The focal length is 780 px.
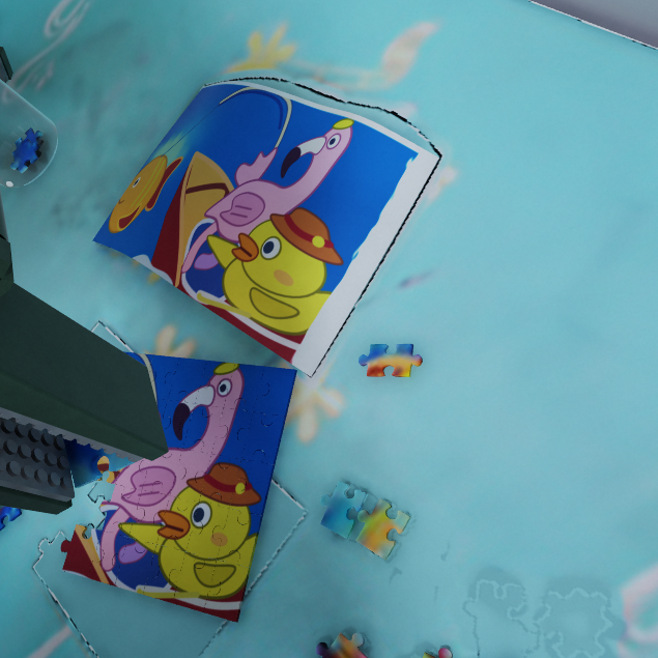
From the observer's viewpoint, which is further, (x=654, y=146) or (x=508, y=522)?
(x=654, y=146)

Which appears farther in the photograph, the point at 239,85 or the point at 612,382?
the point at 239,85

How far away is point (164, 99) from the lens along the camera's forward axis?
423 mm

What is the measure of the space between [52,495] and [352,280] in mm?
180

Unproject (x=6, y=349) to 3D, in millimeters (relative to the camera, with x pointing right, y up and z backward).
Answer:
(-55, -4, -131)

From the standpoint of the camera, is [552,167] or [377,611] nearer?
[377,611]

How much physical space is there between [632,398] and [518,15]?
0.593 feet

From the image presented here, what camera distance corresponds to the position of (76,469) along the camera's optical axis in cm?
18.0

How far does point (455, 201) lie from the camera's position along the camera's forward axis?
325 millimetres

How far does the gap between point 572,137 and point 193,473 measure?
207 mm

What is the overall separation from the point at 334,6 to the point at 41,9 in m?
0.228

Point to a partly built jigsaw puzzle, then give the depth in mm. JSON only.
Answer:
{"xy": [237, 454], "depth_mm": 322}

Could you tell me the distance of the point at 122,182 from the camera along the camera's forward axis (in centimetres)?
41.3

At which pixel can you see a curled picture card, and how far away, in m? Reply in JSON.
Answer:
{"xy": [260, 158], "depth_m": 0.355}

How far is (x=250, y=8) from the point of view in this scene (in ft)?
1.380

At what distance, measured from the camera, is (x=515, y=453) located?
0.278 metres

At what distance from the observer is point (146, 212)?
1.229 feet

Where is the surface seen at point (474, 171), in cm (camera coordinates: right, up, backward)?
(6.1, 6.6, -32.6)

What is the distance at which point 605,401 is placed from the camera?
272 mm
